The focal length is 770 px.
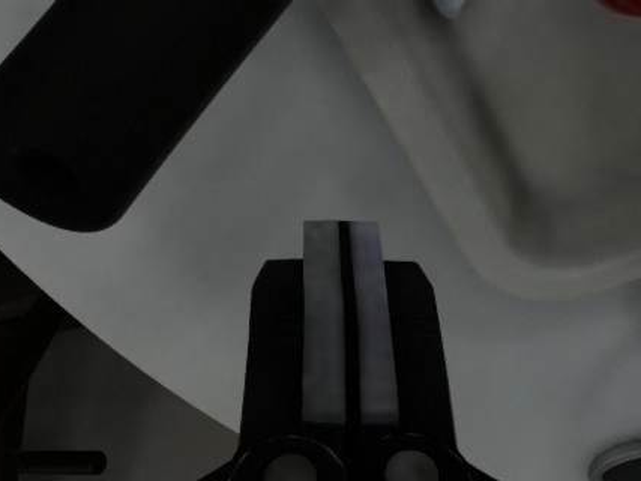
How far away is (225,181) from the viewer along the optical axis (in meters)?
0.250

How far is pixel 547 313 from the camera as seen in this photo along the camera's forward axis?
291mm

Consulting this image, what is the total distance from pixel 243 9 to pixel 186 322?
196 millimetres

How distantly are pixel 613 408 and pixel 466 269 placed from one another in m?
0.109

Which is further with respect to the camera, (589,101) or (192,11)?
(589,101)

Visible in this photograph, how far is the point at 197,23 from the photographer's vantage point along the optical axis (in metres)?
0.115

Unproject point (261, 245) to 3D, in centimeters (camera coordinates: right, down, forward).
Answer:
(-2.0, 0.2, 26.9)

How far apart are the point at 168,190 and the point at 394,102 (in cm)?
9.2

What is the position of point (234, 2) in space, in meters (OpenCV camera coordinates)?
(-0.013, -0.035, 0.114)

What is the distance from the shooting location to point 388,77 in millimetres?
189

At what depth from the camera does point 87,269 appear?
278 millimetres

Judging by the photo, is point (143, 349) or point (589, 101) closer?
point (589, 101)

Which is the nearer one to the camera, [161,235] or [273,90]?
[273,90]

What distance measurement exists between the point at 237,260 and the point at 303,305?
0.178 meters

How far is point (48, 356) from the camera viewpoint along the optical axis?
125.6 centimetres

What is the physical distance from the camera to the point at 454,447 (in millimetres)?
87

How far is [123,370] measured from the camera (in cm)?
116.6
